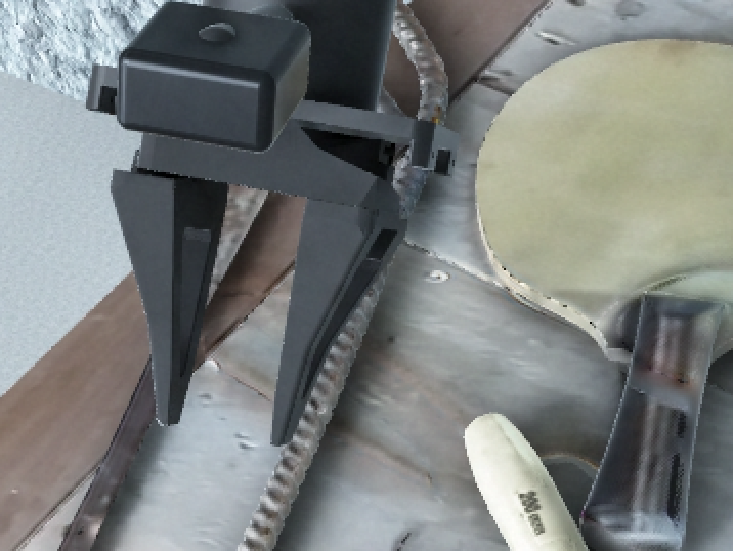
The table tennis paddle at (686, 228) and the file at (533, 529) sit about 15.7 cm from each other.
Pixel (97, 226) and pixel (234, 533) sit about 143.9 cm from each other.
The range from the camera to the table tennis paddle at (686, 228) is 86.0 cm.
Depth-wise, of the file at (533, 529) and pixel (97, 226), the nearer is the file at (533, 529).
